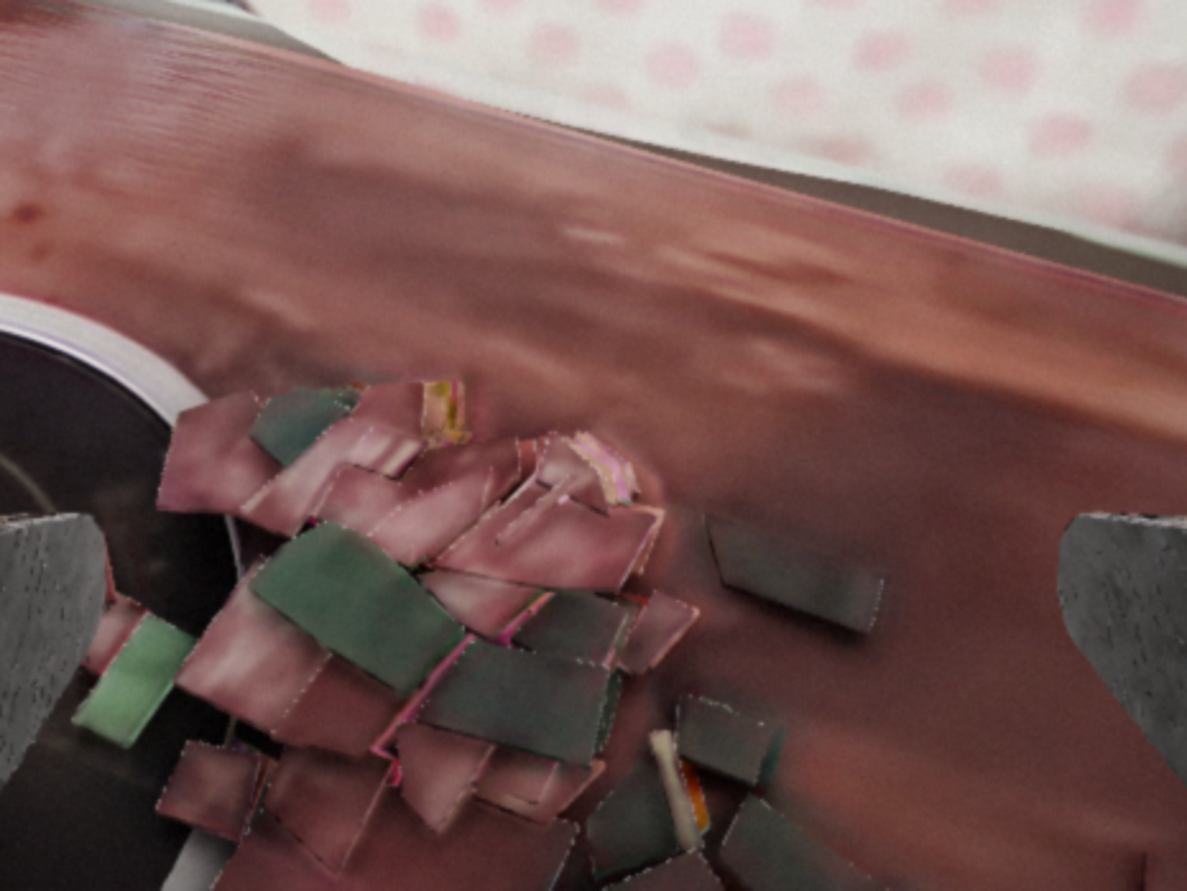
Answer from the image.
End to end, the dark green offcut located at column 529, row 703 spans about 44 mm.
End to end, the green offcut located at column 335, row 611 spans about 58 mm.
To fit around the dark green offcut located at column 529, row 703, the fingers should spread 29 mm.
